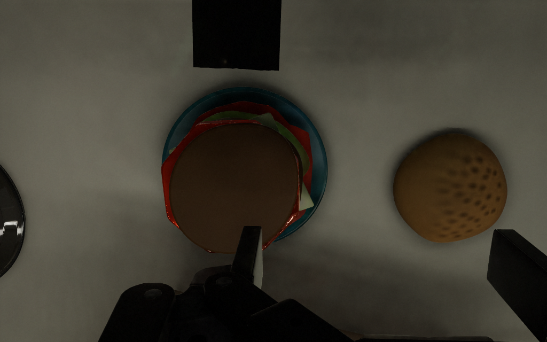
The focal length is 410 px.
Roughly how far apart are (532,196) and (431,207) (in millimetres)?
76

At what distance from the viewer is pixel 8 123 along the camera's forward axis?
248 mm

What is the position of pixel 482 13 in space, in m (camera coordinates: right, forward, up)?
(0.118, 0.233, 0.089)

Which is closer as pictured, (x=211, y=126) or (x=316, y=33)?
(x=211, y=126)

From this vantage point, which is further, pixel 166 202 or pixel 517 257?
pixel 166 202

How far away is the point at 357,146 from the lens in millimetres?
253

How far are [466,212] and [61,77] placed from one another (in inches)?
9.79

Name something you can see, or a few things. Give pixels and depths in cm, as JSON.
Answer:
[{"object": "brown disc", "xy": [251, 166], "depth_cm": 19.1}, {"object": "toy burger bun", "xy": [442, 179], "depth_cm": 23.7}]

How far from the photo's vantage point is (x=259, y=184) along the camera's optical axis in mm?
193

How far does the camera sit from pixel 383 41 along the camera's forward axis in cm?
23.6

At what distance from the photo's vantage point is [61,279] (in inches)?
10.92

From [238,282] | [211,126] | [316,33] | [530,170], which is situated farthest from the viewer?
[530,170]

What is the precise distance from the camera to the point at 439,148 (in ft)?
0.79

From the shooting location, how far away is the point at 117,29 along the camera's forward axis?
0.767ft

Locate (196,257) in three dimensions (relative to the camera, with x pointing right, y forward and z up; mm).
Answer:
(-51, 273, -57)

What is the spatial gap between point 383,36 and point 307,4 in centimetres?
4.7

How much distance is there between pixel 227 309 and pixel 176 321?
0.01m

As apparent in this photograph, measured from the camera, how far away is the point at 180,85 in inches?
9.55
